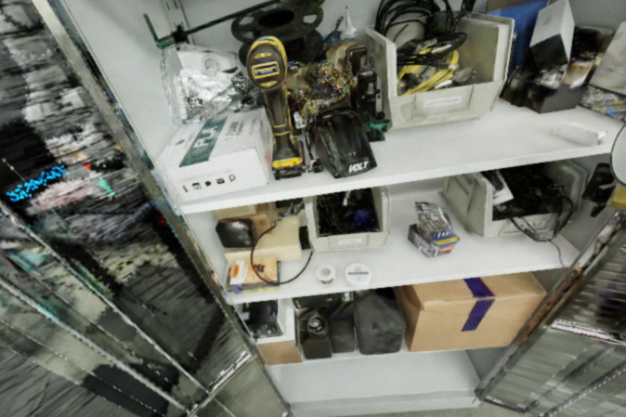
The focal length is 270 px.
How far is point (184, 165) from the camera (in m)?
0.47
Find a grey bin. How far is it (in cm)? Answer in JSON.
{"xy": [347, 242], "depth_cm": 71.8}
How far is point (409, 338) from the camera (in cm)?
91.5
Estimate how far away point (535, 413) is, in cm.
106.9
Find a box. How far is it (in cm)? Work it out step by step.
Position in the image: (552, 32)
Endpoints: (533, 32), (572, 38)
Apparent size = √((572 - 533)² + (38 - 32)²) = 39 px
True size ≈ 8.0 cm
Depth = focal length × true size / apparent size = 270 × 8.0 / 39 = 55.4 cm
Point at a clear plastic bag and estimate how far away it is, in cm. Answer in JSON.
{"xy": [194, 105], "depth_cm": 57.4}
